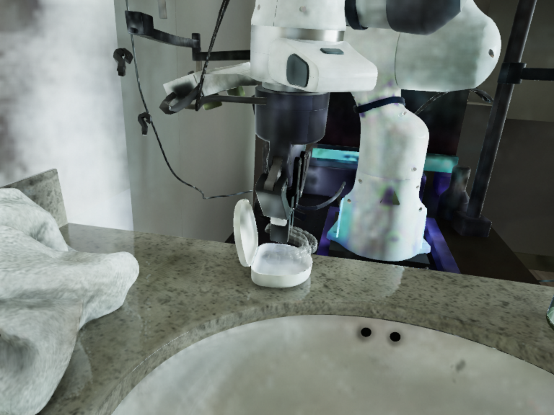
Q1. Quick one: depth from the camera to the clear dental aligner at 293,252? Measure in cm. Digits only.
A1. 39.9

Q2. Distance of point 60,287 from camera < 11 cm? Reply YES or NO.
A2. NO

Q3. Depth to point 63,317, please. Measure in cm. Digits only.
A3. 27.8

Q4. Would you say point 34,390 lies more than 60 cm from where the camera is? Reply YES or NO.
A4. NO

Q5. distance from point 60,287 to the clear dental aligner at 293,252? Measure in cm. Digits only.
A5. 21.6

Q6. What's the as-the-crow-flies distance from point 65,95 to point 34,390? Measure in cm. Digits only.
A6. 41.7

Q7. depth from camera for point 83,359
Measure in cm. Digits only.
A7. 29.7

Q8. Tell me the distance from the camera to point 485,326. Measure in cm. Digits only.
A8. 37.0

